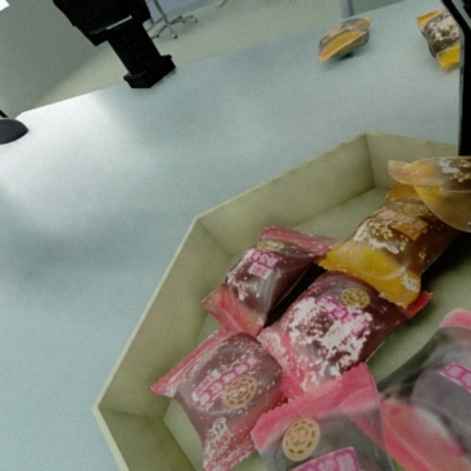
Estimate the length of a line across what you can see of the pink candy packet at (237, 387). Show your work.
True size ≈ 4.1 cm
Edges: (193, 427), (273, 357)
Size in pixels = √((273 - 193)² + (427 - 357)²) = 106 px
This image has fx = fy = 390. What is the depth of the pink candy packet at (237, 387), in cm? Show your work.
Distance from the camera = focal length · true size / size in pixels = 390 · 4.1 / 106 = 15.1 cm
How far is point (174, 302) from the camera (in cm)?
21.0
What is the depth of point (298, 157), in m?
0.31
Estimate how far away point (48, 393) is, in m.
0.24
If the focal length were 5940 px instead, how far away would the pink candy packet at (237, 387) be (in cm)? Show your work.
Distance from the camera = focal length · true size / size in pixels = 5940 · 4.1 / 106 = 229.8 cm
